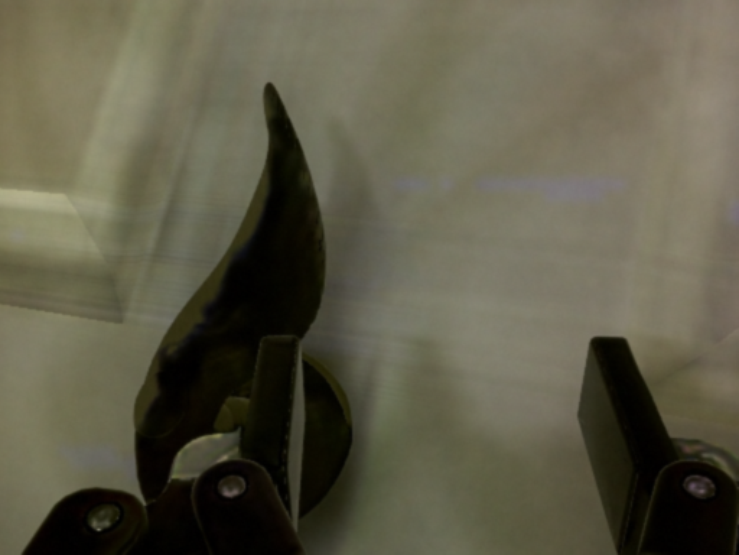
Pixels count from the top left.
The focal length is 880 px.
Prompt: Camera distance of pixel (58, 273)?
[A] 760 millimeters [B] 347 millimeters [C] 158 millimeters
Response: [B] 347 millimeters

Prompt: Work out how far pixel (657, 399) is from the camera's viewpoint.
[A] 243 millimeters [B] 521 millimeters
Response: [A] 243 millimeters

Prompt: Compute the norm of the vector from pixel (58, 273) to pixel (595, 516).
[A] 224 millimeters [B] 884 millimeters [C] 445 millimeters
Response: [A] 224 millimeters

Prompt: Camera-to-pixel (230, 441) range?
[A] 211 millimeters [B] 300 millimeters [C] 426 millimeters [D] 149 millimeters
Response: [D] 149 millimeters

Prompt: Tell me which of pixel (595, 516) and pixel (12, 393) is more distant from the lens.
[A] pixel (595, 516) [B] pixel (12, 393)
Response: [B] pixel (12, 393)

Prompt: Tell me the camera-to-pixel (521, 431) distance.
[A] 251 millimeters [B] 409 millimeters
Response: [A] 251 millimeters

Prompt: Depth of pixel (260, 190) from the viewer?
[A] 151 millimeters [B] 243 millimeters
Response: [B] 243 millimeters

